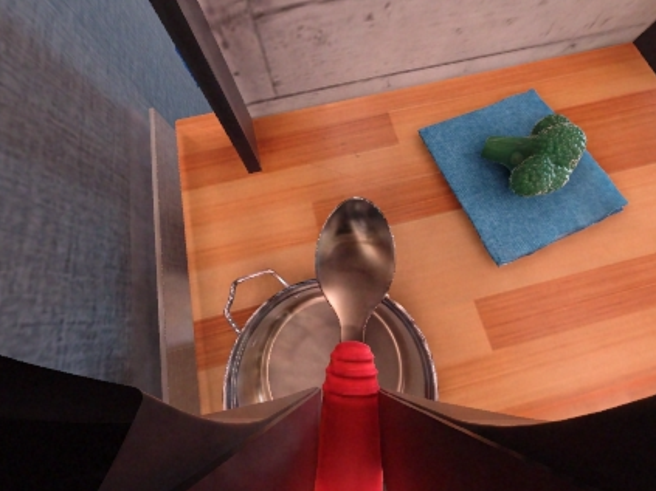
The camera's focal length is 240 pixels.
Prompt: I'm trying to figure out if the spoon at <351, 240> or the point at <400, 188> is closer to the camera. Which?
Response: spoon at <351, 240>

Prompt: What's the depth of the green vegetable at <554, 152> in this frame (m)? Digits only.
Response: 0.130

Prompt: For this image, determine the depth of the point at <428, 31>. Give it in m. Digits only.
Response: 0.152

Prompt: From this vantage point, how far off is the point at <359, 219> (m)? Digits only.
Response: 0.098

